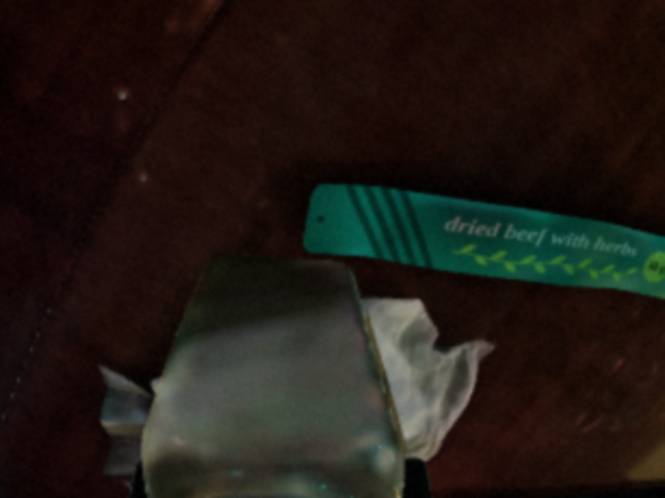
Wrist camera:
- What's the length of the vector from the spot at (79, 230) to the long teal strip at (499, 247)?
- ~7.9in
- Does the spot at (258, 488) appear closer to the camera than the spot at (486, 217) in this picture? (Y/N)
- Y
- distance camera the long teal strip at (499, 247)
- ~10.0in
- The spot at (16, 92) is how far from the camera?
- ~8.9in
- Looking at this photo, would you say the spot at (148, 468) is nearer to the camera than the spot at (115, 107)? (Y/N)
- Y
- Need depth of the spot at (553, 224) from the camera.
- ~9.9in
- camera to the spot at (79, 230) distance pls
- ~10.0in
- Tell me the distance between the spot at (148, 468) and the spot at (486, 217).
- ~8.0in
